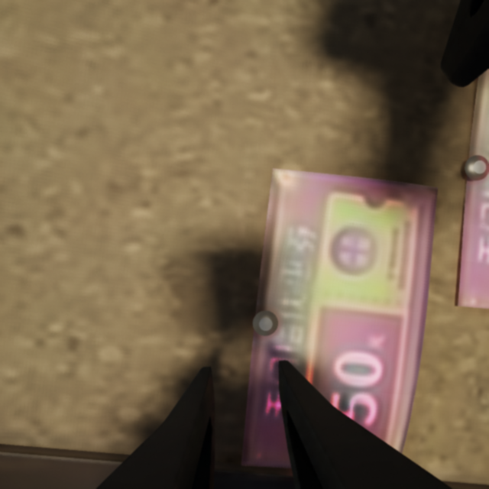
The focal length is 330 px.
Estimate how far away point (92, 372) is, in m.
0.138
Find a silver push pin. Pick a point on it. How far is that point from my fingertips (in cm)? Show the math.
Where the fingertips would meet: at (245, 378), depth: about 10.9 cm
Silver push pin: at (267, 323), depth: about 13.6 cm
Ahead = object depth - fingertip depth = 13.6 - 10.9 = 2.7 cm
Right of the fingertips: about 0.9 cm
Down from the fingertips: about -1.2 cm
Total distance = sqrt(ahead^2 + right^2 + down^2) = sqrt(2.7^2 + 0.9^2 + (-1.2)^2) = 3.1 cm
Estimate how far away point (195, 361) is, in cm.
14.0
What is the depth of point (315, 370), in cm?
14.0
